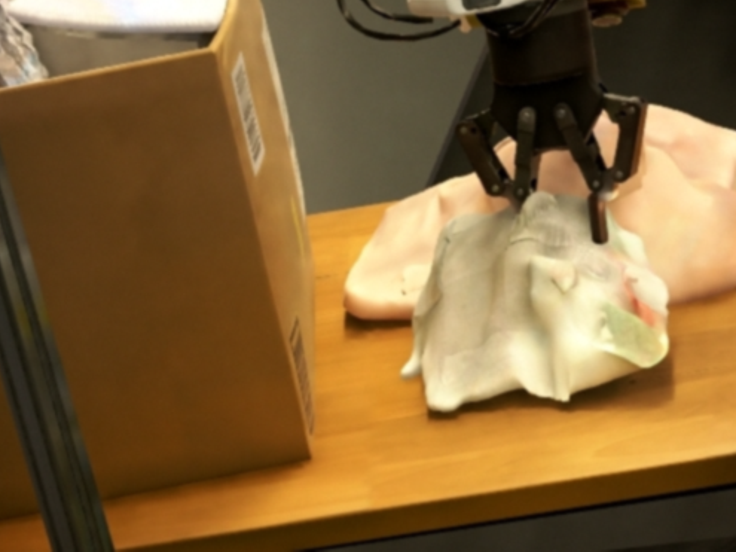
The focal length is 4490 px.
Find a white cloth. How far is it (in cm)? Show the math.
Position in the image: (570, 317)
Opposite edges: (415, 308), (665, 286)
Span in the image = sqrt((665 - 415)^2 + (308 - 286)^2) = 251 px
Physical span: about 18.6 cm
Depth = focal length * physical span / span in the image = 4490 * 18.6 / 251 = 332.7 cm
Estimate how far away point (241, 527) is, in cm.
307.8
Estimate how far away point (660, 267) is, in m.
3.302
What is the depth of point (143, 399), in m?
3.140
